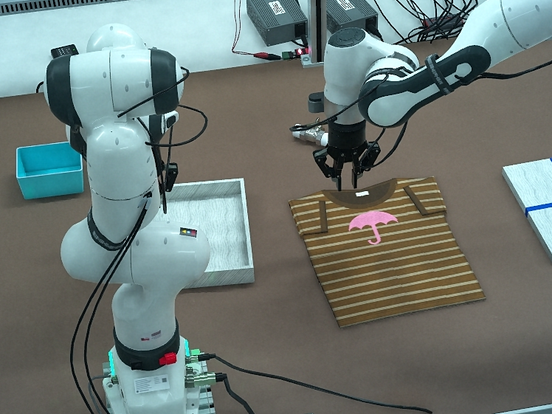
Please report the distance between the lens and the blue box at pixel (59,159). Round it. 3.0 m.
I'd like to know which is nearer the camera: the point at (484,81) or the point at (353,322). The point at (353,322).
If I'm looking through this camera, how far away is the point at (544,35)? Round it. 2.3 m.
